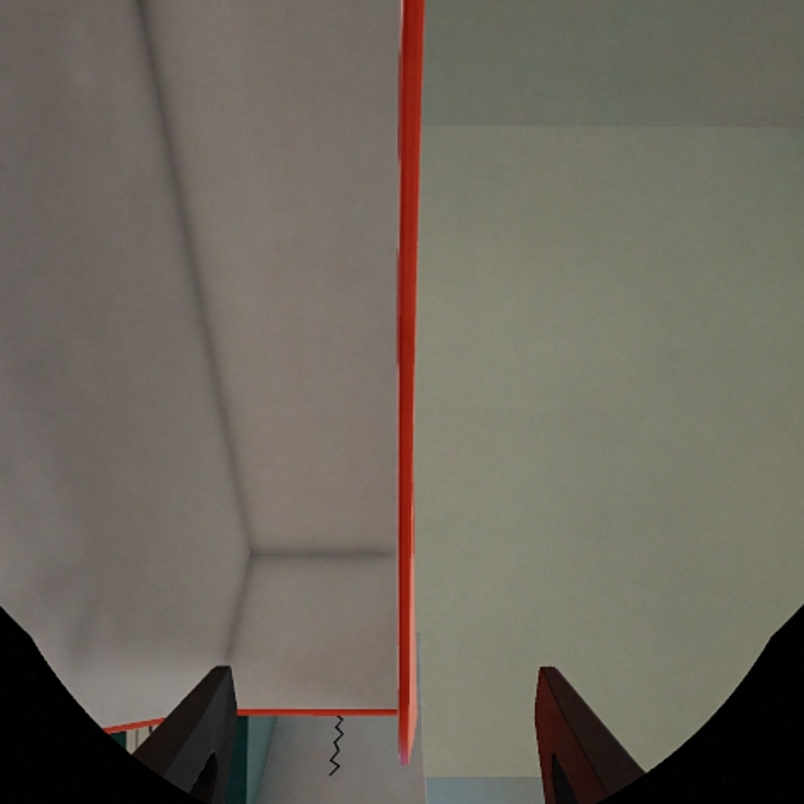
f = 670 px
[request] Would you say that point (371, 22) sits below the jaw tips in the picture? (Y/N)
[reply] N
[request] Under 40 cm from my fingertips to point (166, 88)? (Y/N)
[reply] Y
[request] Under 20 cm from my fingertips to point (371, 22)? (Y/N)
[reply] N
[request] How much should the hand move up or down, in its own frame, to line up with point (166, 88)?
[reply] up by 10.4 cm
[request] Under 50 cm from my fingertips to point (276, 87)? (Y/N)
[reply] Y
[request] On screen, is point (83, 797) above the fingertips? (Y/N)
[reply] N
